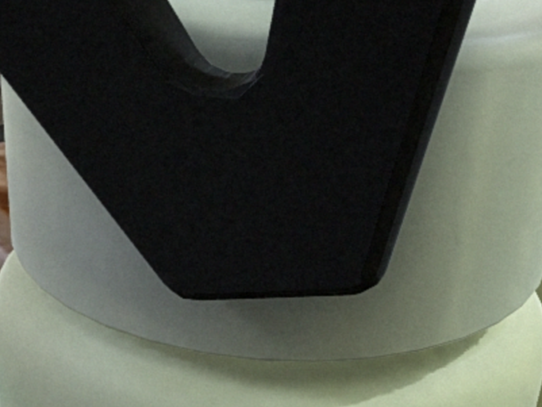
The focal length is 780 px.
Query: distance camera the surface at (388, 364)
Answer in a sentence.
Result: The photo places the surface at (388, 364) at a depth of 63 mm.
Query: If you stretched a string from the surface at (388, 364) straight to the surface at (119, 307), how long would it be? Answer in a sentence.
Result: The segment joining the surface at (388, 364) and the surface at (119, 307) has a length of 22 mm.
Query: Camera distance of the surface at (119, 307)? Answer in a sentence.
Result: The surface at (119, 307) sits 60 mm from the camera.
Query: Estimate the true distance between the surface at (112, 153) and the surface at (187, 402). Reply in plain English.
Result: Straight-line distance, the surface at (112, 153) to the surface at (187, 402): 23 mm.
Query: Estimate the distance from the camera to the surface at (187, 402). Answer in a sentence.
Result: The distance between the lens and the surface at (187, 402) is 60 mm.
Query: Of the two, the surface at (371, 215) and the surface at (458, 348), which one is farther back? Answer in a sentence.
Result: Of the surface at (371, 215) and the surface at (458, 348), the camera is farther from the surface at (458, 348).
